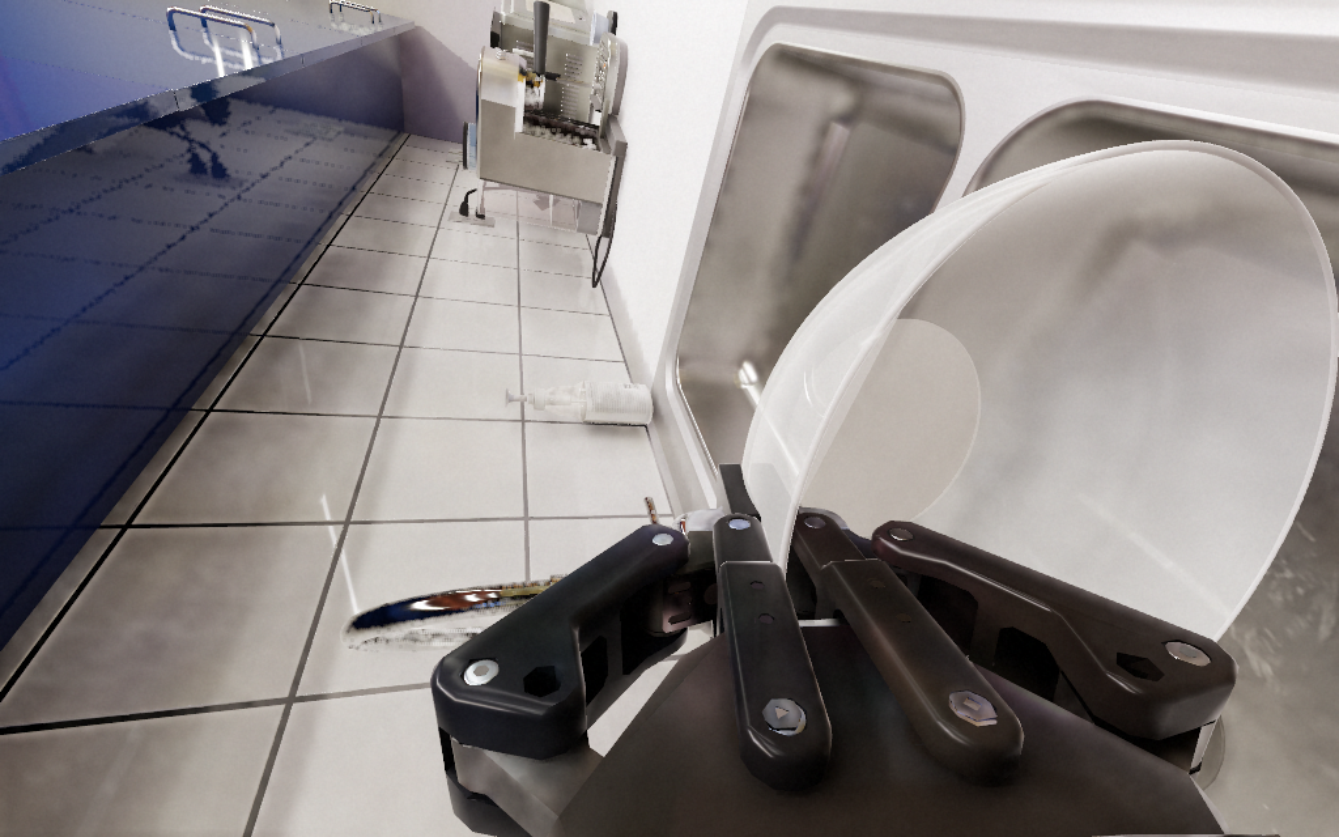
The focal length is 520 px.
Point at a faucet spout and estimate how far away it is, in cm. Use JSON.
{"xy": [356, 634], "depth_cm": 30.4}
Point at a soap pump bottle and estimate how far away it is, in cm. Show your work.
Pixel: (606, 411)
Edges: (504, 396), (652, 405)
Apparent size = sqrt((652 - 504)^2 + (405 - 396)^2) = 148 px
True size: about 22.5 cm
Distance = focal length * true size / apparent size = 520 * 22.5 / 148 = 79.1 cm
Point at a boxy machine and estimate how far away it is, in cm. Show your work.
Pixel: (521, 181)
Edges: (476, 128), (625, 157)
Apparent size = sqrt((625 - 476)^2 + (157 - 128)^2) = 152 px
True size: about 29.9 cm
Distance = focal length * true size / apparent size = 520 * 29.9 / 152 = 102.3 cm
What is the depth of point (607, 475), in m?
0.77
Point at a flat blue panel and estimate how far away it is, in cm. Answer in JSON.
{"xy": [42, 100], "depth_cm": 43.0}
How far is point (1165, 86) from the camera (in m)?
0.21
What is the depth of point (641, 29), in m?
1.04
